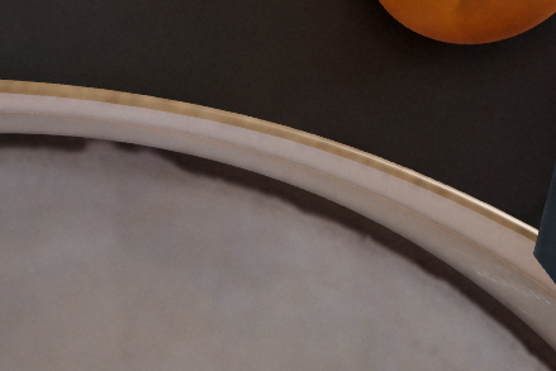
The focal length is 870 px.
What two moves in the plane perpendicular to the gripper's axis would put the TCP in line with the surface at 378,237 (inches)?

It's 2.0 in to the right and 2.2 in down.

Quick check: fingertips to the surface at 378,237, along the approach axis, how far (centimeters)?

7.9 cm in the pointing direction.

